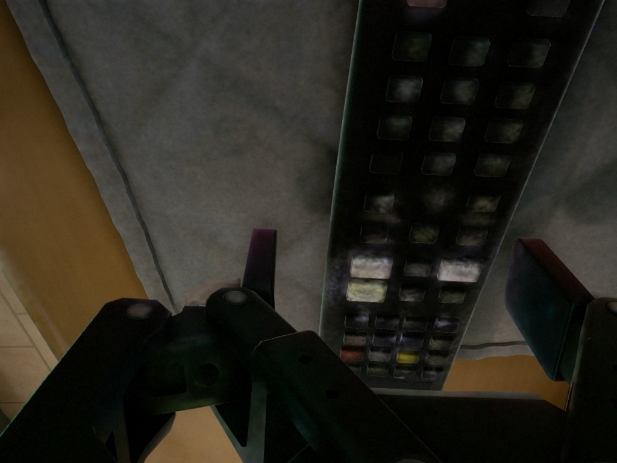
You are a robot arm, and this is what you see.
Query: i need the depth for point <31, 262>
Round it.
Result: approx. 0.21m
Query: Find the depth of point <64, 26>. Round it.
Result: approx. 0.14m
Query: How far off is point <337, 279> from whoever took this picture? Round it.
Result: approx. 0.17m
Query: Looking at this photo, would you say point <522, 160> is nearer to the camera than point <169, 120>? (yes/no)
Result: yes
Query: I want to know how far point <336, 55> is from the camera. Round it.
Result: approx. 0.14m
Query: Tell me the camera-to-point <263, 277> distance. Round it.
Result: approx. 0.14m
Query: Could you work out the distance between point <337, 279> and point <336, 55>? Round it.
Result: approx. 0.06m
